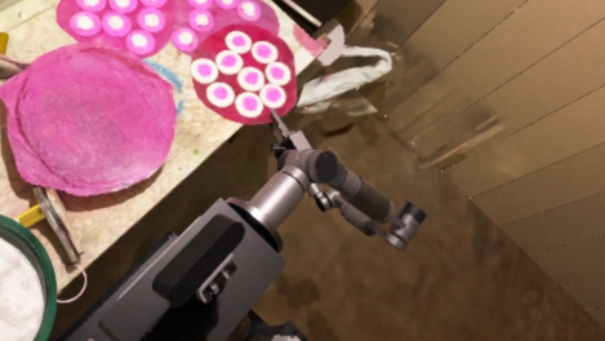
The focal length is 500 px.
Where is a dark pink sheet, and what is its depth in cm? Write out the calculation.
Position in the image: (236, 80)
Endpoints: (192, 78), (295, 70)
Size in pixels = √((295 - 192)² + (78 - 70)²) = 103 px
True size ≈ 33.7 cm
Depth = focal length × true size / size in pixels = 500 × 33.7 / 103 = 163.6 cm
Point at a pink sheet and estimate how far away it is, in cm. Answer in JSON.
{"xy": [83, 105], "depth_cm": 125.4}
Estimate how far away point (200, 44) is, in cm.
153.3
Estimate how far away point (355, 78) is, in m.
2.052
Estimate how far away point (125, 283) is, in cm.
165.1
